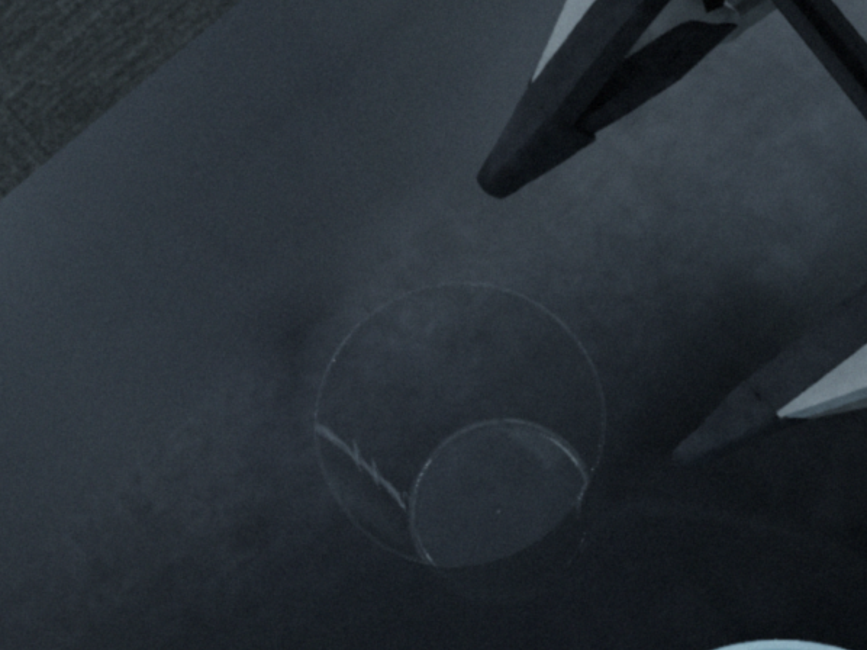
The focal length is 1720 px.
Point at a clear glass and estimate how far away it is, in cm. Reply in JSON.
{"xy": [460, 428], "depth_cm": 52.8}
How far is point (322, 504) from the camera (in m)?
0.54
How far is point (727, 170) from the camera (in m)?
0.54
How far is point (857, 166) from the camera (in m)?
0.54
